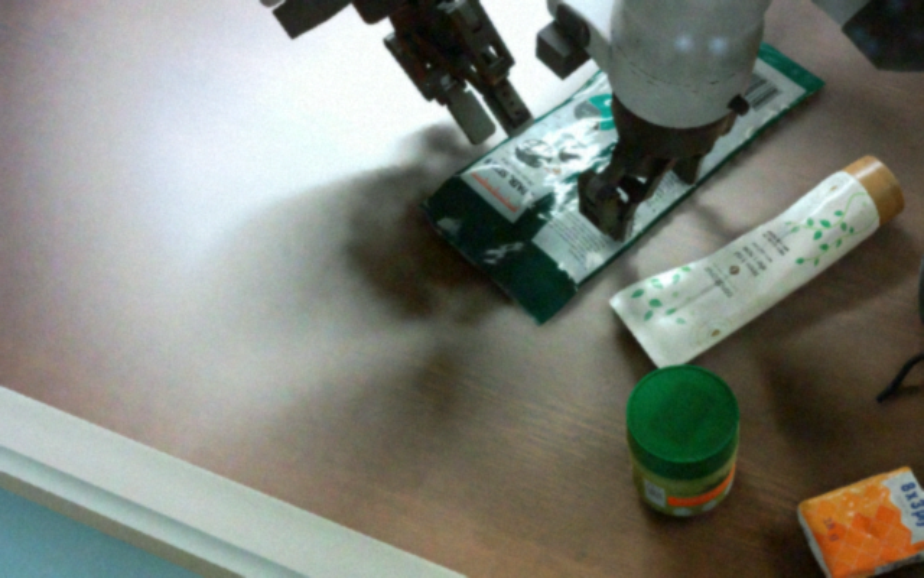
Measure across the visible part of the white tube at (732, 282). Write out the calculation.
Real span ≈ 20.6 cm
Edge pixels: (635, 336), (900, 190)
Span in pixels = sqrt((900 - 635)^2 + (336 - 190)^2) = 303 px
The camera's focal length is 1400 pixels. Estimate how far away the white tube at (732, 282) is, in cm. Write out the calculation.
Distance from the camera = focal length * real span / span in pixels = 1400 * 20.6 / 303 = 95.2 cm
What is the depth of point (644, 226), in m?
1.008
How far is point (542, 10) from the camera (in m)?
1.147
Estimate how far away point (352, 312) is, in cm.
100.9
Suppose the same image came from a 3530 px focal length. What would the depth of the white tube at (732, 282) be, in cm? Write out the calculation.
Distance from the camera = focal length * real span / span in pixels = 3530 * 20.6 / 303 = 240.0 cm
